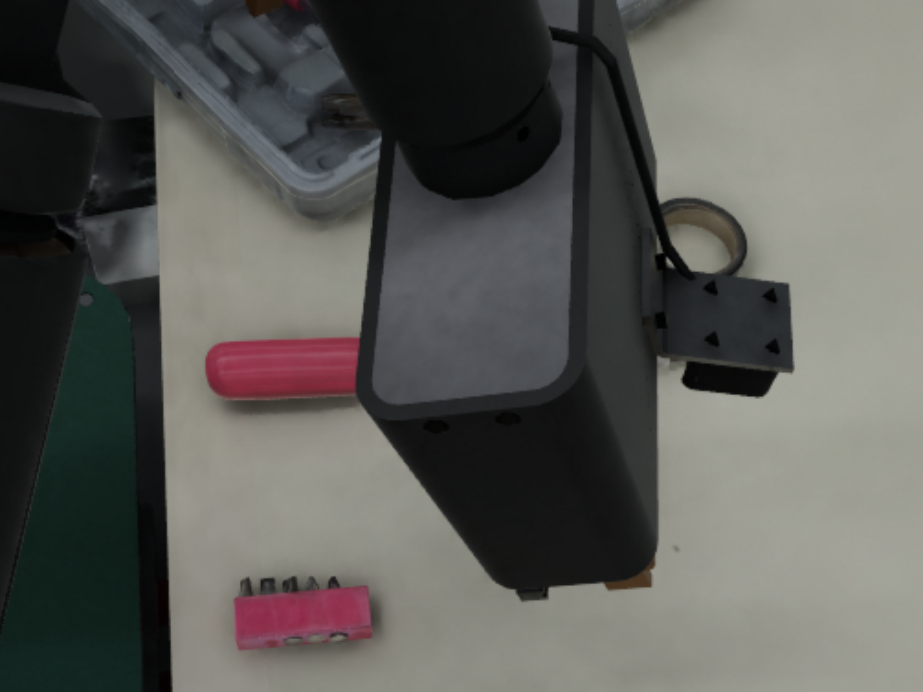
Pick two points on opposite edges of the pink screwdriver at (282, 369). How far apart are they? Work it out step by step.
Actual span ≈ 2.1 cm
Opposite edges: (281, 339), (283, 398)
Span in the image = sqrt((283 - 281)^2 + (398 - 339)^2) = 59 px
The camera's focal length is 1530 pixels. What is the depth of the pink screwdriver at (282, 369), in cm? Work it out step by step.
Distance = focal length * actual span / span in the image = 1530 * 2.1 / 59 = 54.5 cm
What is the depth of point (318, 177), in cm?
59.5
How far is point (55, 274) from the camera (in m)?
0.27
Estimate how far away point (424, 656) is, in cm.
53.2
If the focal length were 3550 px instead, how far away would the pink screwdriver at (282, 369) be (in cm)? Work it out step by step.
Distance = focal length * actual span / span in the image = 3550 * 2.1 / 59 = 126.4 cm
